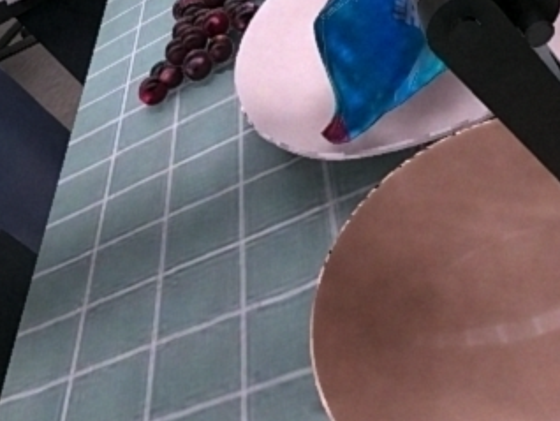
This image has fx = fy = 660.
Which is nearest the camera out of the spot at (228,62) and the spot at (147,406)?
The spot at (147,406)
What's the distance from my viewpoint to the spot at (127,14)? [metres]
0.558 m
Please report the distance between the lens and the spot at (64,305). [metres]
0.356 m
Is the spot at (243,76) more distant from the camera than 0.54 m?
No
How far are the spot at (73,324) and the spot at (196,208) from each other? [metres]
0.085 m
